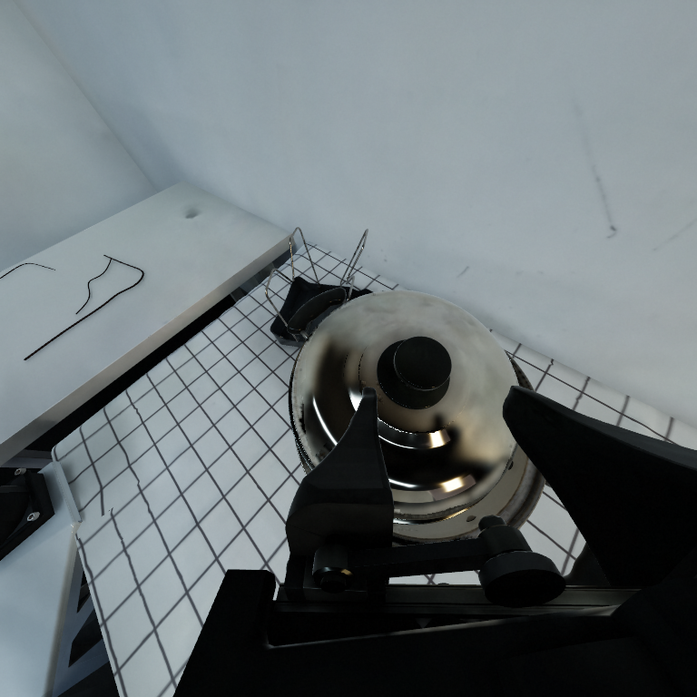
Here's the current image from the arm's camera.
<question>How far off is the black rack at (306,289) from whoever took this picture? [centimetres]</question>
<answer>47.0</answer>
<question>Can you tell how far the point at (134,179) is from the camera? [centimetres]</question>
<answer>109.7</answer>
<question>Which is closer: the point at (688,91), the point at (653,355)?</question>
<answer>point at (688,91)</answer>
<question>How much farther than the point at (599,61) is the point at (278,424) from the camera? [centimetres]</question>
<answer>17.9</answer>
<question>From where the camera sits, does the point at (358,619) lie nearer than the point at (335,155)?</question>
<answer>yes</answer>
